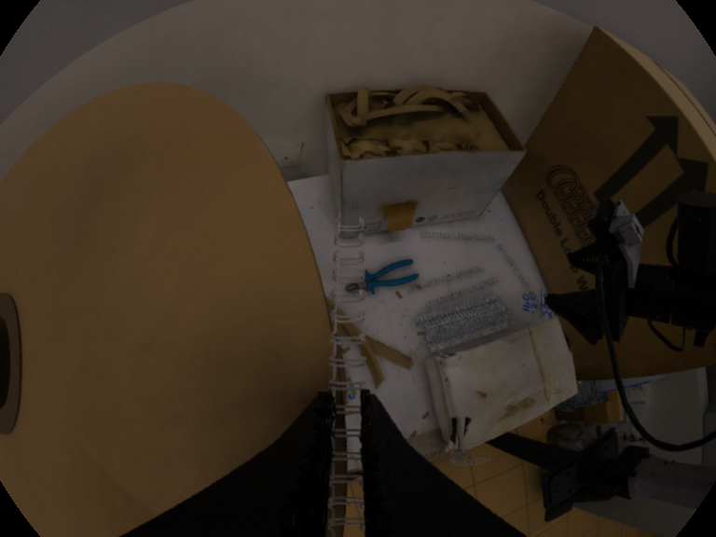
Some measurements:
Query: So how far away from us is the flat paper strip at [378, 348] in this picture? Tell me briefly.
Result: That's 51.2 cm.
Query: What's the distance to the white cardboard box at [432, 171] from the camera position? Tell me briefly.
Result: Its depth is about 42.0 cm.
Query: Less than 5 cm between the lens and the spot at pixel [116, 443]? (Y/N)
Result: N.
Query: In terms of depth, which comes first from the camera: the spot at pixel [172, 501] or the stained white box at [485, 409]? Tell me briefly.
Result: The spot at pixel [172, 501] is closer to the camera.
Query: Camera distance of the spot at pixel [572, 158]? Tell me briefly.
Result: The depth is 39.0 cm.
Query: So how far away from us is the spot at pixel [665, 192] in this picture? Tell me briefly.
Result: Approximately 22.4 cm.
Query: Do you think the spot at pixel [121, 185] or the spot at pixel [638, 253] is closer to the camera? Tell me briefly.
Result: Closer: the spot at pixel [121, 185]
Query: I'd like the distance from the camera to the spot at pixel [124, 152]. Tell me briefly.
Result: Estimated at 13.8 cm.
